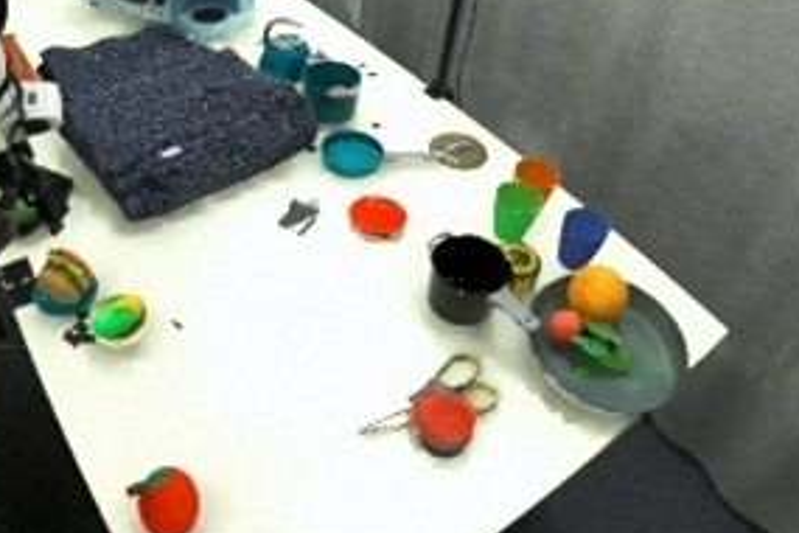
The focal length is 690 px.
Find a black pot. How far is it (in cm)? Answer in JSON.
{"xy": [475, 270], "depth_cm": 100.1}
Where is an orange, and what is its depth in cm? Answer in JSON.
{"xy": [590, 304], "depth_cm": 90.2}
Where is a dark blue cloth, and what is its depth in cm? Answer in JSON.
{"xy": [180, 138], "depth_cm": 110.1}
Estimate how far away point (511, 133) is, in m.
1.841
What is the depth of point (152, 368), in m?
0.872
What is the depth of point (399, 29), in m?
2.126
